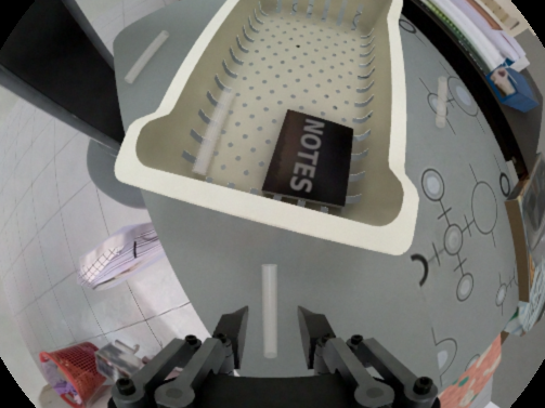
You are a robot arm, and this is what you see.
1. Tell me how far into the scene the lavender striped cloth at (129, 253) sits, measured from the camera.
about 65.7 centimetres
2. Order point (318, 35) and the red mesh laundry basket at (86, 352) by distance to the camera: which is closest?
point (318, 35)
3. When you look at this photo, can you tell me which of the two, the white plastic slotted basket at (396, 222) or point (241, 56), is positioned farther away from the camera that took it?
point (241, 56)
4. depth from camera for the black notebook at (305, 166)
about 17.5 centimetres
